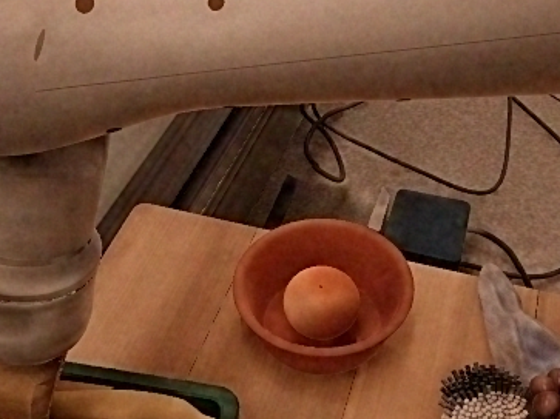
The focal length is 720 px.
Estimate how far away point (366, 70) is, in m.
0.301
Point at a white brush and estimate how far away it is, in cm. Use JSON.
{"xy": [494, 399], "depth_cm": 59.4}
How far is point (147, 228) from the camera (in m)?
0.807
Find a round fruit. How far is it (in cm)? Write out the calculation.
Pixel: (335, 296)
Opposite edges: (284, 303), (359, 303)
Apparent size = 359 - 284 = 75 px
Real size ≈ 6.9 cm
Depth = focal length · real size / apparent size = 720 · 6.9 / 75 = 66.2 cm
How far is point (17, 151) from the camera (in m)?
0.327
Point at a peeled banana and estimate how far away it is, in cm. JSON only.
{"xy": [90, 405], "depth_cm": 51.4}
